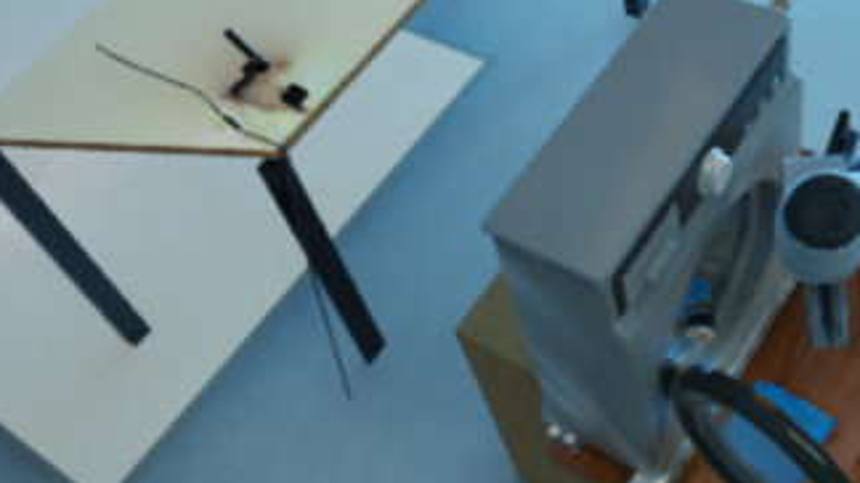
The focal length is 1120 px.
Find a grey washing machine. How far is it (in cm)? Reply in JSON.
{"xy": [558, 205], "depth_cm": 109.1}
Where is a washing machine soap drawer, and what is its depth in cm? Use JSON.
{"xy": [662, 250], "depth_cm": 109.7}
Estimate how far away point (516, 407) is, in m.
1.88
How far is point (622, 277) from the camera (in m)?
1.06
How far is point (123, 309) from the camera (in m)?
2.52
